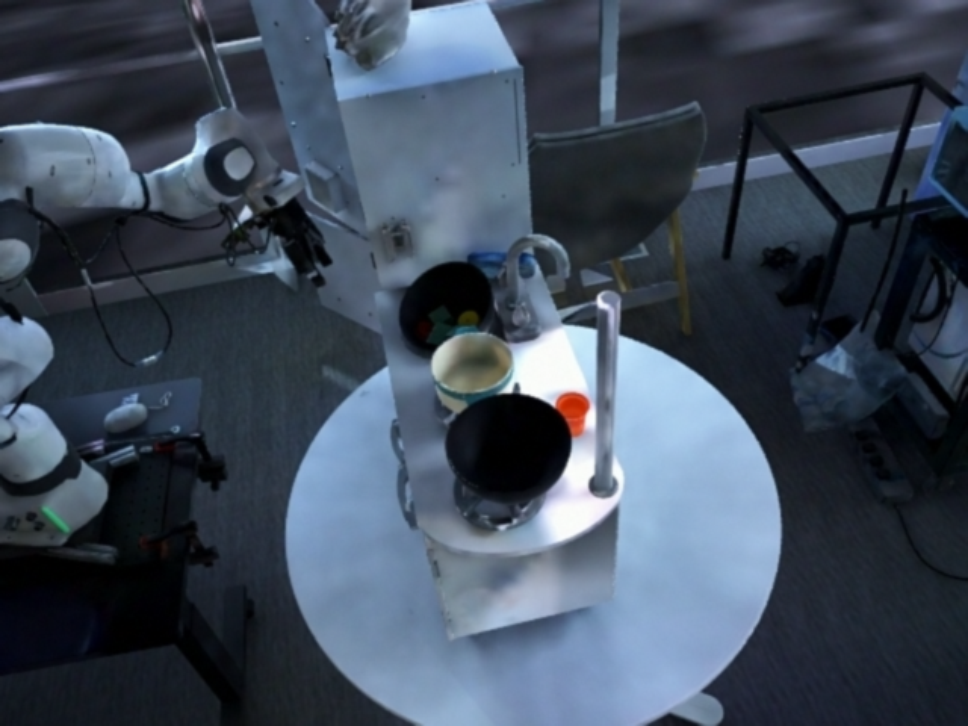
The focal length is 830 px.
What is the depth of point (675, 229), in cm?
286.5
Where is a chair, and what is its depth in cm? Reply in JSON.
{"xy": [613, 177], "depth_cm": 234.0}
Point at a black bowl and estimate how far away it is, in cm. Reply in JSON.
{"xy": [502, 428], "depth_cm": 121.1}
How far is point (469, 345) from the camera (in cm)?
130.3
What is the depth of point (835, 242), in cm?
241.1
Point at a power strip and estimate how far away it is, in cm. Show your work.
Location: (865, 446)
Edges: (855, 422), (900, 502)
Size in the image = sqrt((900 - 855)^2 + (502 - 422)^2) = 92 px
Physical size: about 28.3 cm
Depth = focal length * physical size / size in the image = 830 * 28.3 / 92 = 255.3 cm
